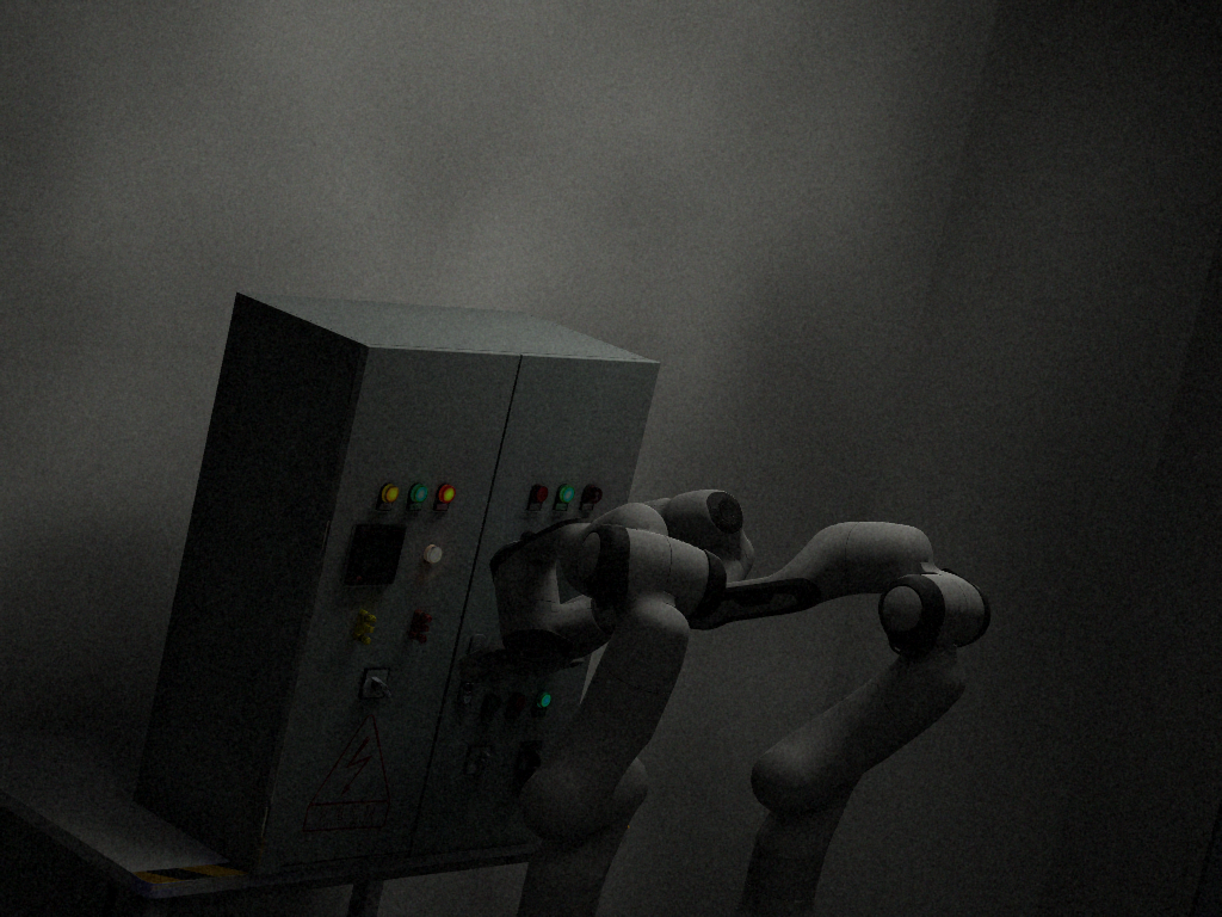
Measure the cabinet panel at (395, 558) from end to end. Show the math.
Real size ≈ 83.6 cm
Opposite edges: (328, 866), (441, 348)
Size in pixels = √((441 - 328)² + (866 - 348)²) = 530 px
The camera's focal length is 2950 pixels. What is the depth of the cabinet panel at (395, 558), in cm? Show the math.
Depth = focal length × real size / size in pixels = 2950 × 83.6 / 530 = 465.3 cm
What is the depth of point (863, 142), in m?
6.139
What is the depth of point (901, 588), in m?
4.352
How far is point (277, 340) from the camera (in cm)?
448.6
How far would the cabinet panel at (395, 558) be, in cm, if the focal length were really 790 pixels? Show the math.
Depth = focal length × real size / size in pixels = 790 × 83.6 / 530 = 124.6 cm
